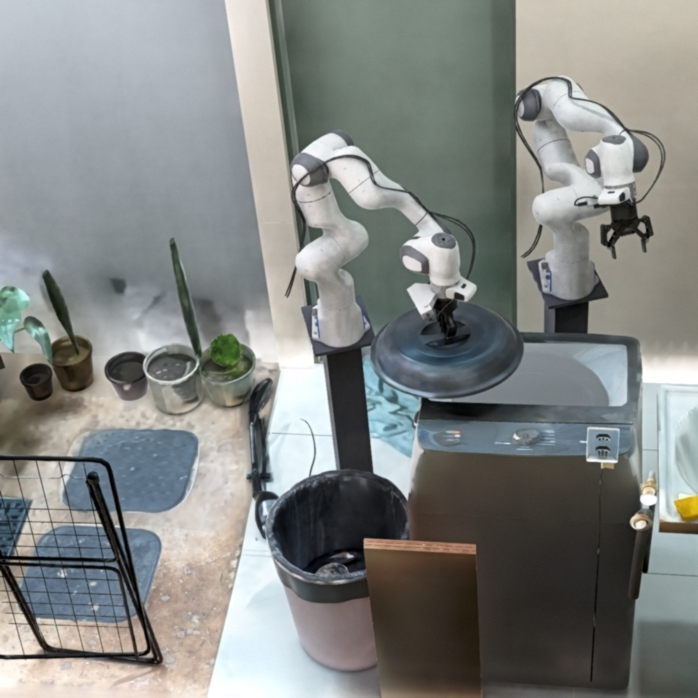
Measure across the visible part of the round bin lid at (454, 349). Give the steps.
Real span ≈ 45.4 cm
Edges: (370, 360), (523, 341)
Span in pixels = √((523 − 370)² + (360 − 341)²) = 154 px
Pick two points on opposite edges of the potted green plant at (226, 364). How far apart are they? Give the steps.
Real span ≈ 30.1 cm
Edges: (221, 406), (231, 333)
Span in pixels = √((231 − 221)² + (406 − 333)²) = 74 px
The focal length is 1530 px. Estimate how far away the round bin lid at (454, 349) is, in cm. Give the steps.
Depth = focal length × real span ÷ span in pixels = 1530 × 45.4 ÷ 154 = 451.1 cm
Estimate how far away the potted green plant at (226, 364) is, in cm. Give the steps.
Depth = focal length × real span ÷ span in pixels = 1530 × 30.1 ÷ 74 = 622.3 cm
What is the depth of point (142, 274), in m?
5.989
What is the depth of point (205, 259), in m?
5.890
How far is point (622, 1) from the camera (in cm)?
485.1
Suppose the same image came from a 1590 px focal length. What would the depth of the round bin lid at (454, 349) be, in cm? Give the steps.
Depth = focal length × real span ÷ span in pixels = 1590 × 45.4 ÷ 154 = 468.7 cm
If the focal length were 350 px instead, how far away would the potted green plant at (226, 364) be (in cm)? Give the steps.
Depth = focal length × real span ÷ span in pixels = 350 × 30.1 ÷ 74 = 142.4 cm
